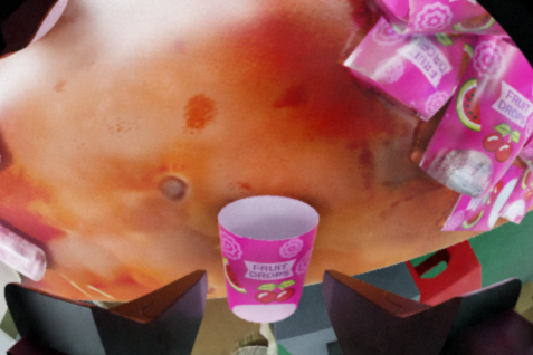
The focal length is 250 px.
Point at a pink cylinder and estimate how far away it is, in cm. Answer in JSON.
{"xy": [250, 251], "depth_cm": 9.4}
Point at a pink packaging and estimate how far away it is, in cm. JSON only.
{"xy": [496, 112], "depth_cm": 5.5}
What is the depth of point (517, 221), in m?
0.119
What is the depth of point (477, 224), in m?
0.121
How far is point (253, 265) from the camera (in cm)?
9.8
